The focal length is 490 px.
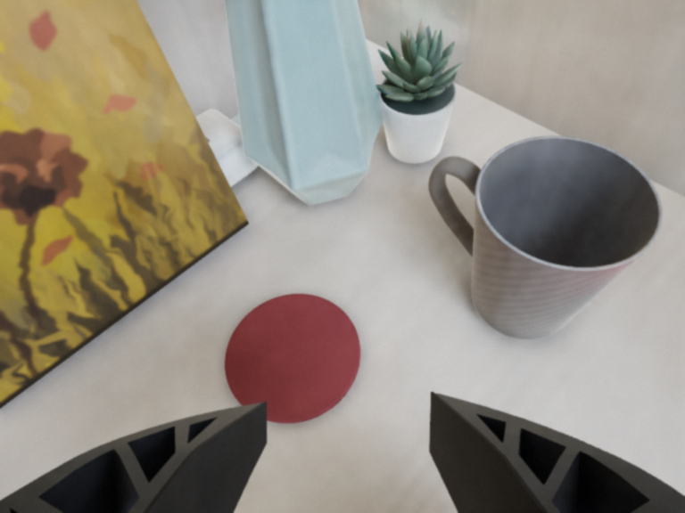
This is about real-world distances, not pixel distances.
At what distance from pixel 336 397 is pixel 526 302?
0.410 ft

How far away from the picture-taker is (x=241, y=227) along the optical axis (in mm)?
378

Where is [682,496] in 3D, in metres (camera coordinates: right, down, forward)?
(0.048, 0.034, 0.069)

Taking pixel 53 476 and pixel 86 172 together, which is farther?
pixel 86 172

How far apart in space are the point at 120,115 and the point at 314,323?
0.17 m

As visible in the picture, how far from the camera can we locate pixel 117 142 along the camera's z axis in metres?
0.29

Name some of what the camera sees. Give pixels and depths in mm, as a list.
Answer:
- small potted succulent (411, 90): 347 mm
- light blue vase (325, 113): 309 mm
- grey mug (530, 201): 301 mm
- red round coaster (294, 370): 310 mm

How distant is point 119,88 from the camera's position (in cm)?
27.3

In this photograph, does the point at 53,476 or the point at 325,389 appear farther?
the point at 325,389

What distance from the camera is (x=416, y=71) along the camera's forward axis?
1.115 feet

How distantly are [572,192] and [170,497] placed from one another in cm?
27.8

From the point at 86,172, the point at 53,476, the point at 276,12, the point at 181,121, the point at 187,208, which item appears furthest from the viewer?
the point at 187,208

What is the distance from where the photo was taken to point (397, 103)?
0.36 metres

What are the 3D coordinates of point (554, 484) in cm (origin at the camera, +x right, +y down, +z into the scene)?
(3.1, 3.4, 7.2)

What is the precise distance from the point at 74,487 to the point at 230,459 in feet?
0.10

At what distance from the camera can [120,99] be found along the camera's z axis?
27.6 cm

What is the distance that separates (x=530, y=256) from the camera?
223mm

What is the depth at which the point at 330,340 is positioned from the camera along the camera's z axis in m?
0.32
